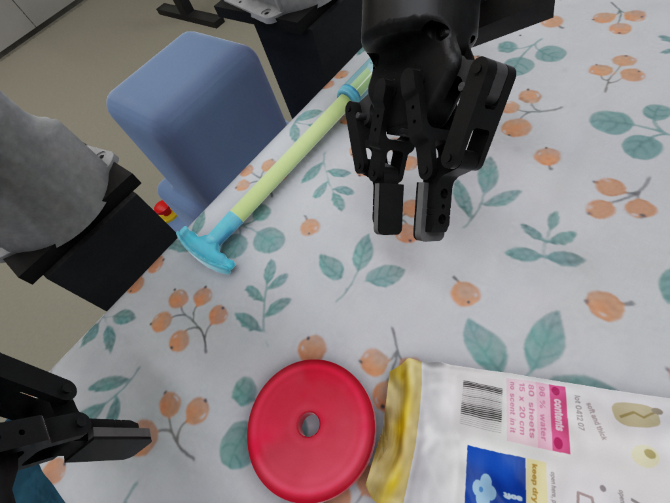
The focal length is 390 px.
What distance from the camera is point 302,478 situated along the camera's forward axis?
0.270 metres

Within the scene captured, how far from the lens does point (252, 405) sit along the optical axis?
1.003ft

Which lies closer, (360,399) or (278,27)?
(360,399)

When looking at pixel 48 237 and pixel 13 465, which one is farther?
pixel 48 237

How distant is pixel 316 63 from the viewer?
2.159 feet

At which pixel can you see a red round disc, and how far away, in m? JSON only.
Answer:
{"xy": [345, 448], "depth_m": 0.274}

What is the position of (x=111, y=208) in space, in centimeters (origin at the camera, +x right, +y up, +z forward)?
(-27.9, 5.3, 48.8)

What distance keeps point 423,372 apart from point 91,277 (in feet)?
1.427

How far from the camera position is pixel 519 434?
0.776 ft

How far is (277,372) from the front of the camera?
1.030 feet

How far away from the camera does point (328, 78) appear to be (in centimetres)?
67.9

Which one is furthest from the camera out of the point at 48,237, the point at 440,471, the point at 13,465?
the point at 48,237

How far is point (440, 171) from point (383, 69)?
91 millimetres

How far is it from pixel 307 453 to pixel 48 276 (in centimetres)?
37.8

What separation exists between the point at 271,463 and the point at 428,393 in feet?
0.404

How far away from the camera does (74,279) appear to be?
480 millimetres

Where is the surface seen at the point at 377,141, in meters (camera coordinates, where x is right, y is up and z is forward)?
(0.030, 0.077, 0.272)

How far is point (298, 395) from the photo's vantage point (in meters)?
0.300
